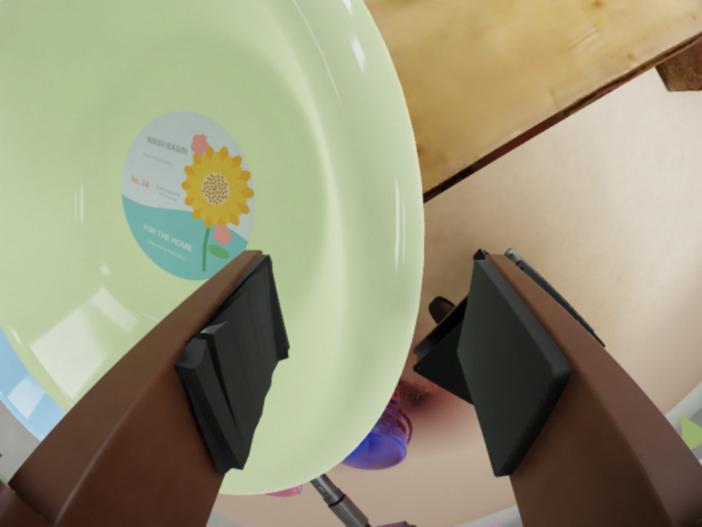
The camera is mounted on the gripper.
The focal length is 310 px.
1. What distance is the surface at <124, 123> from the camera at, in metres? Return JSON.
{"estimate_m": 0.195}
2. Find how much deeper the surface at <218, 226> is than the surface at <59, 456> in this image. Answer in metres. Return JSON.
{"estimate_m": 0.204}
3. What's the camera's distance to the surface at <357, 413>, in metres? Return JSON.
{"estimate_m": 0.091}
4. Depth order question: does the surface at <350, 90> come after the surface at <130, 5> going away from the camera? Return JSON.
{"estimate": false}
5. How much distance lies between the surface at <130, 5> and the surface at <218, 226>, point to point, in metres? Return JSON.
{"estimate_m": 0.172}
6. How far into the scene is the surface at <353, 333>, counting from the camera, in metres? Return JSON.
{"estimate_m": 0.083}
